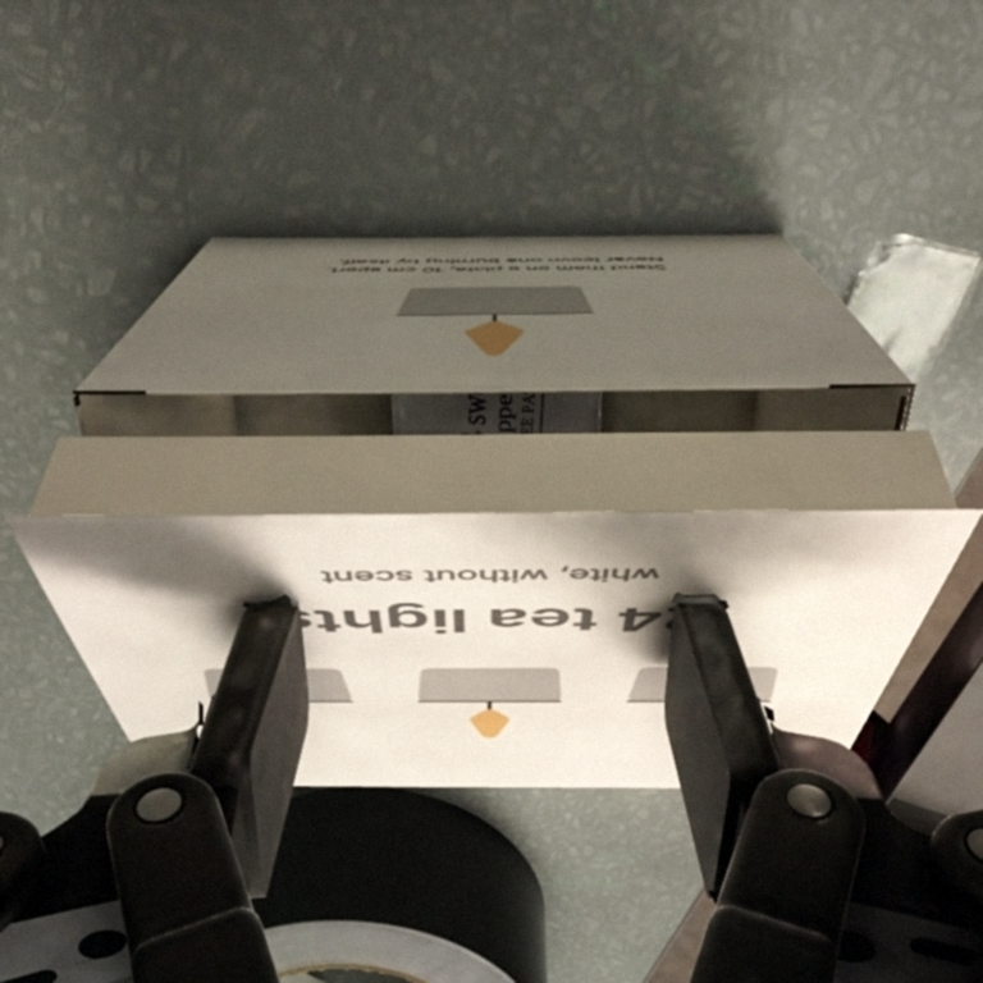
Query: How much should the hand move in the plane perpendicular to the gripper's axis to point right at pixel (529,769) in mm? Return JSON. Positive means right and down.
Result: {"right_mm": 8, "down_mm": 41}
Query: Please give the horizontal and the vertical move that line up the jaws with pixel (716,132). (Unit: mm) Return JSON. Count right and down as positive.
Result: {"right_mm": 50, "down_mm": -59}
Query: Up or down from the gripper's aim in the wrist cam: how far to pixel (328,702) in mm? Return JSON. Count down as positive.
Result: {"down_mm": 18}
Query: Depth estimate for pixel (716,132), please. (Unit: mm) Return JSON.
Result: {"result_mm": 234}
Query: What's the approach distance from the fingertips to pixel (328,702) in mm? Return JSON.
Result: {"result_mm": 7}
